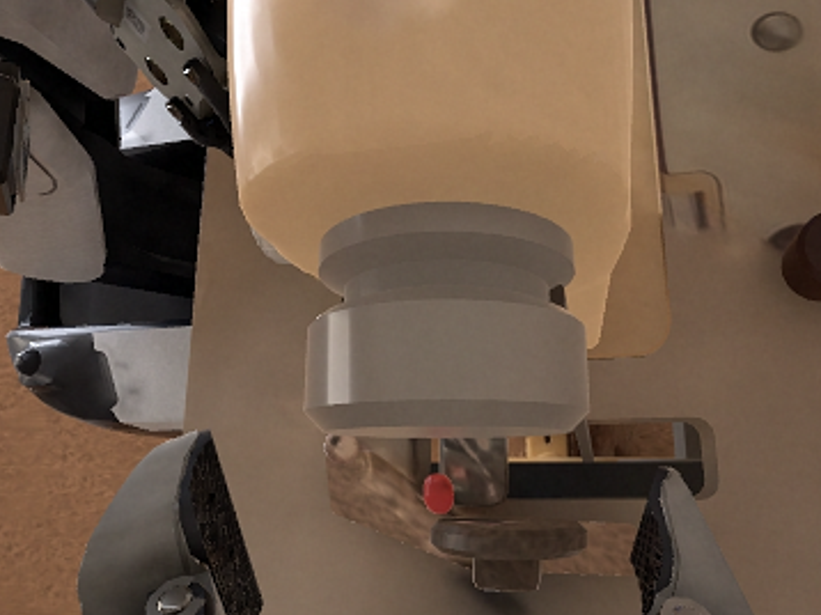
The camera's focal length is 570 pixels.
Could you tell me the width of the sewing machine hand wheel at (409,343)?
6.2 cm

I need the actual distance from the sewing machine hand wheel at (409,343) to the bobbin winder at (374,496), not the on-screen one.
22.2 cm

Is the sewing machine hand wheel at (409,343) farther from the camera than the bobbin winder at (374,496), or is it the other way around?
the bobbin winder

